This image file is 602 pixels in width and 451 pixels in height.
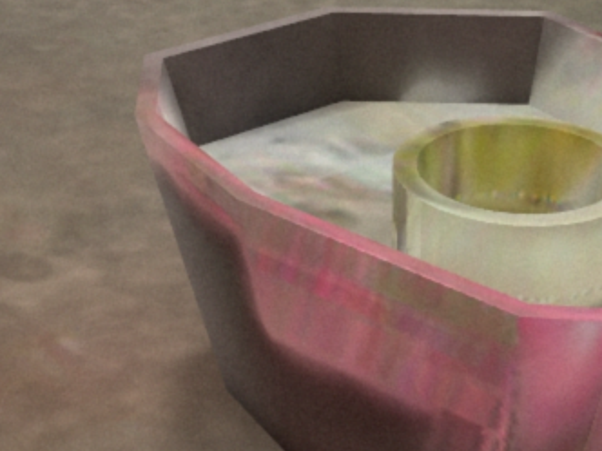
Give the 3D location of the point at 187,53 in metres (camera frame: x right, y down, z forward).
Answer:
(-0.037, -0.056, 0.452)

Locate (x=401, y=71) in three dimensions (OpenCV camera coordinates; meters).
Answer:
(0.036, -0.055, 0.490)

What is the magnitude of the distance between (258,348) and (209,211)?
4.7 centimetres

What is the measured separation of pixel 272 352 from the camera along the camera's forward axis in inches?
15.56

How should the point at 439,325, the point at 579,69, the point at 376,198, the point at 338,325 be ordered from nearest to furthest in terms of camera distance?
1. the point at 439,325
2. the point at 338,325
3. the point at 376,198
4. the point at 579,69

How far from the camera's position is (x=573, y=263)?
0.35m

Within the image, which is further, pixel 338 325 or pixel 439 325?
pixel 338 325

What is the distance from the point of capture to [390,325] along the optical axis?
0.35 meters

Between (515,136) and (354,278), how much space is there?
0.259 ft

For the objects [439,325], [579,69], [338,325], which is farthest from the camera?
[579,69]

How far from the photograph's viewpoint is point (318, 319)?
0.37 meters

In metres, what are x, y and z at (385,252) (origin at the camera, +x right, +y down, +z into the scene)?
(0.021, 0.007, 0.336)

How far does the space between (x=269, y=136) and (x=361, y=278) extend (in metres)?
0.13

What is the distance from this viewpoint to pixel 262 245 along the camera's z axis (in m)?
0.37

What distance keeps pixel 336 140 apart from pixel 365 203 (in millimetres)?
47

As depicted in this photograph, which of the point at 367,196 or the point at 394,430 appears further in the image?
the point at 367,196

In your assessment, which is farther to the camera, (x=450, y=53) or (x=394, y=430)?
(x=450, y=53)

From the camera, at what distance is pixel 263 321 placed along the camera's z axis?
389 millimetres

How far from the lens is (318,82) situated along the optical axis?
486 millimetres

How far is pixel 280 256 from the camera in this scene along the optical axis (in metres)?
0.36

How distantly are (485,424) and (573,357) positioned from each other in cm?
3.7

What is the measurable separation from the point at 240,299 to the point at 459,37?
14.4 cm

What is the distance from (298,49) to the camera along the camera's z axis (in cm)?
47.8
